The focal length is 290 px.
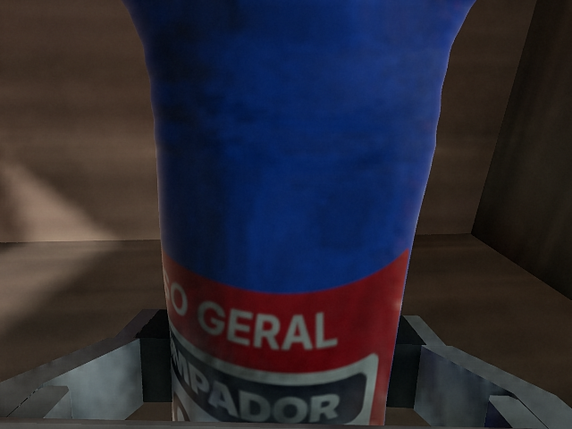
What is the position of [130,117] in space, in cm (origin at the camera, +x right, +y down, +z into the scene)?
(-15.8, -9.8, 29.2)

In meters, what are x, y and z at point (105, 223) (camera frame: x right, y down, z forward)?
(-0.209, 0.011, 0.332)

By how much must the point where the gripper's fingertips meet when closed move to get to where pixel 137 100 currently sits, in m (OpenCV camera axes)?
(-0.146, -0.150, 0.196)

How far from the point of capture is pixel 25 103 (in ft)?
0.92

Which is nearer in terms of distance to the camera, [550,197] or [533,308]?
[533,308]

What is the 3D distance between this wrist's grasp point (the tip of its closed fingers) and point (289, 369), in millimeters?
43

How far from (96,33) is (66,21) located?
1.01 inches

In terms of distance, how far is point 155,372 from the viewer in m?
0.07

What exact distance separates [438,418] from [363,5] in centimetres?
8.4

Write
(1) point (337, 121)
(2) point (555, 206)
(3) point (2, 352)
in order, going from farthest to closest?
(2) point (555, 206) → (3) point (2, 352) → (1) point (337, 121)

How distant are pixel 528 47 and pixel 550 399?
36.6cm

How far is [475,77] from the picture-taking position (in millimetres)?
301

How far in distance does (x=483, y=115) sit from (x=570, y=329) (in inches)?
8.62

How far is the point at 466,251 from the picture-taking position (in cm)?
32.9

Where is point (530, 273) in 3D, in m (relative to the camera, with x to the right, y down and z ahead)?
(0.245, 0.060, 0.289)

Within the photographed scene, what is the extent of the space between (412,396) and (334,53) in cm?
8.0

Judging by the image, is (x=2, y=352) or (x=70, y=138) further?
(x=70, y=138)

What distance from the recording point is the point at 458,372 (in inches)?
2.46

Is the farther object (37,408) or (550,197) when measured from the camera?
(550,197)

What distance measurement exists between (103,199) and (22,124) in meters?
0.10

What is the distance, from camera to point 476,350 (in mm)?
199

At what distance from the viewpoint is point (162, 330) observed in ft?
0.24

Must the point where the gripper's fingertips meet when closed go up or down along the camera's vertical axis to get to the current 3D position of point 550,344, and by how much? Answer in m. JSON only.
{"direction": "down", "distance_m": 0.056}

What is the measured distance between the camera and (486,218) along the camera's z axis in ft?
1.14

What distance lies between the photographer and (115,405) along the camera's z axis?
66mm

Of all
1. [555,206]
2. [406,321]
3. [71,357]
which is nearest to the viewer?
[71,357]

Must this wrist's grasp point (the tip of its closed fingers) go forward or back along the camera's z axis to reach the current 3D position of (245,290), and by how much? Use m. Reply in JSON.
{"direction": "back", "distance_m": 0.046}
